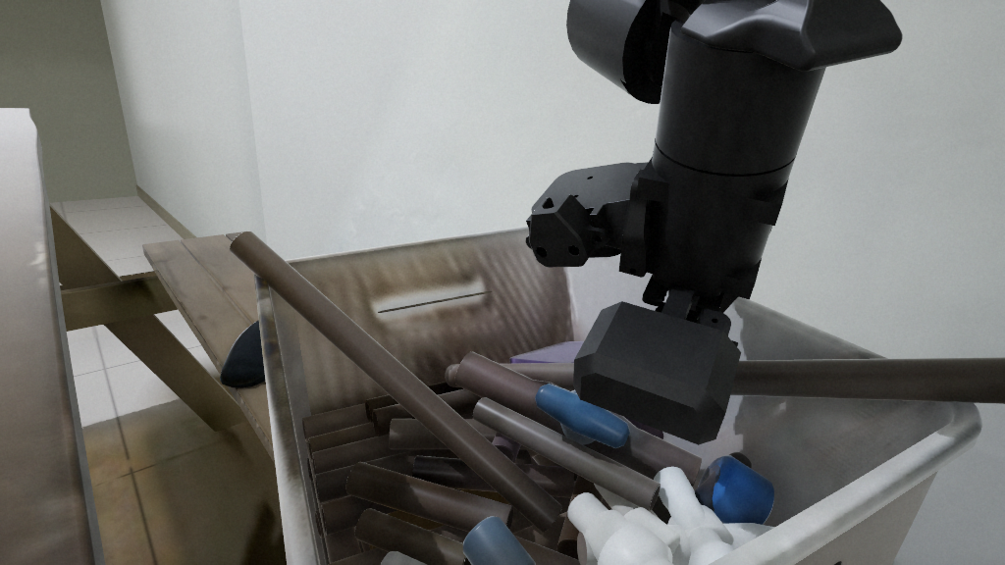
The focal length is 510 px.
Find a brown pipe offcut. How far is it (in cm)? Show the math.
Pixel: (425, 505)
Edge pixels: (347, 477), (511, 525)
Size in pixels = √((511 − 347)² + (525 − 477)²) = 171 px
Real size ≈ 11.5 cm
Depth = focal length × real size / size in pixels = 510 × 11.5 / 171 = 34.3 cm
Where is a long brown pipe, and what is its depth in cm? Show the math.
Pixel: (816, 376)
Edge pixels: (867, 359), (867, 399)
Size in pixels = 399 − 359 = 40 px
Real size ≈ 2.0 cm
Depth = focal length × real size / size in pixels = 510 × 2.0 / 40 = 25.5 cm
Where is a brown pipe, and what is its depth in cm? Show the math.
Pixel: (336, 328)
Edge pixels: (235, 237), (554, 520)
Size in pixels = √((554 − 235)² + (520 − 237)²) = 426 px
Real size ≈ 29.4 cm
Depth = focal length × real size / size in pixels = 510 × 29.4 / 426 = 35.2 cm
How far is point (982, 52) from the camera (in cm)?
36.5
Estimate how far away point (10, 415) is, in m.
0.142
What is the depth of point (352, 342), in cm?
35.3
